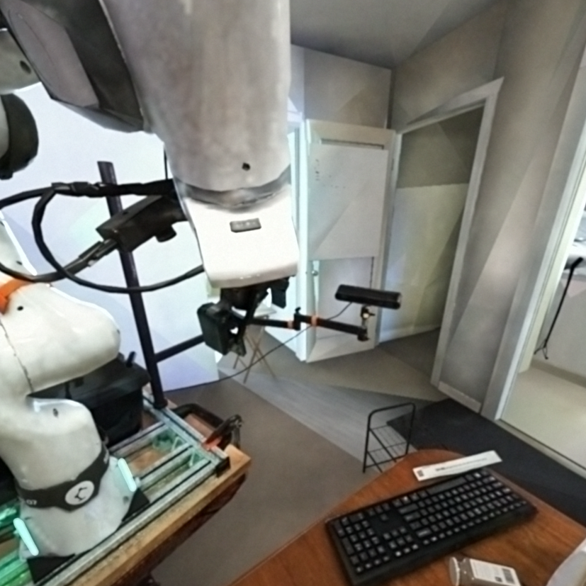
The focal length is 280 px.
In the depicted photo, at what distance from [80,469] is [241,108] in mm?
542

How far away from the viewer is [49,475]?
388mm

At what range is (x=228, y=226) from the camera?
0.656 ft

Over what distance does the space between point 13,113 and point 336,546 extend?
2.868ft

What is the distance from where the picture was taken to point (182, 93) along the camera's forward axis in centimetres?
16.3

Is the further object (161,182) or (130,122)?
(161,182)

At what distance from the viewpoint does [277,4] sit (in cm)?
15.8

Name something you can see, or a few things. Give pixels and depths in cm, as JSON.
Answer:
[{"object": "small pepper shaker", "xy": [492, 585], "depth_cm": 38.8}, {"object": "black keyboard", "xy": [431, 535], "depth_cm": 48.7}, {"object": "shoe rack", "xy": [370, 414], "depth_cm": 141.5}, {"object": "white strip", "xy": [451, 468], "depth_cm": 65.7}]

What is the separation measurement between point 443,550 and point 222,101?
29.37 inches

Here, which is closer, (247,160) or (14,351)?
(247,160)

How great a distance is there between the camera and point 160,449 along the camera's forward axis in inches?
26.48

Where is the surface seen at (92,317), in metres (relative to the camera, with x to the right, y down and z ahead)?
(-0.297, 0.047, 0.434)

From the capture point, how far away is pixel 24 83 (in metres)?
0.334

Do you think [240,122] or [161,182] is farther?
[161,182]

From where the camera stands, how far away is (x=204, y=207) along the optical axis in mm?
206

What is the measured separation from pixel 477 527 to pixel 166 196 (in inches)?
30.89

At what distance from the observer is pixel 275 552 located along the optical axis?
491 millimetres

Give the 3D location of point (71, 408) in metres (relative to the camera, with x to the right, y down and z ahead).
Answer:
(-0.346, 0.191, 0.433)
